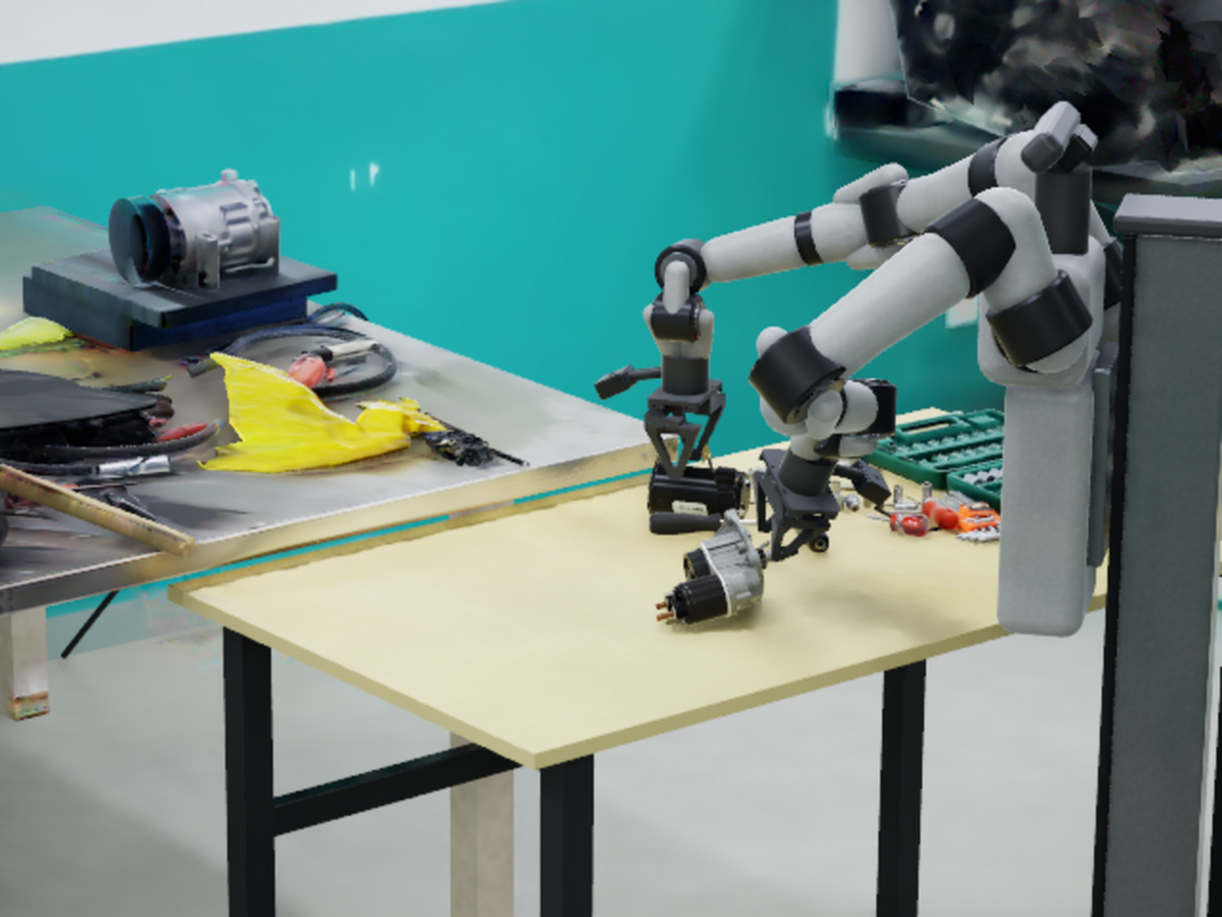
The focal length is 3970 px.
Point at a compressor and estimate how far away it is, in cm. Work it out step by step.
Position in the image: (157, 247)
Endpoints: (112, 254), (278, 217)
Size in pixels = √((278 - 112)² + (254 - 217)²) = 170 px
Physical size ≈ 22.9 cm
Depth = focal length × physical size / size in pixels = 3970 × 22.9 / 170 = 534.8 cm
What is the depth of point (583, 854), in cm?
416.1
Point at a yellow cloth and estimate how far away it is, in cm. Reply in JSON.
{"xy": [283, 413], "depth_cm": 492.2}
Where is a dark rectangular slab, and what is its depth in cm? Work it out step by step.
Position in the image: (90, 293)
Endpoints: (23, 295), (307, 308)
Size in pixels = √((307 - 23)² + (308 - 295)²) = 284 px
Physical size ≈ 39.2 cm
Depth = focal length × physical size / size in pixels = 3970 × 39.2 / 284 = 548.0 cm
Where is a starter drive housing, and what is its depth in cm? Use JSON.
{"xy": [692, 608], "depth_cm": 440.2}
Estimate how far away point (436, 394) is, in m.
5.116
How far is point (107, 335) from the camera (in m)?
5.332
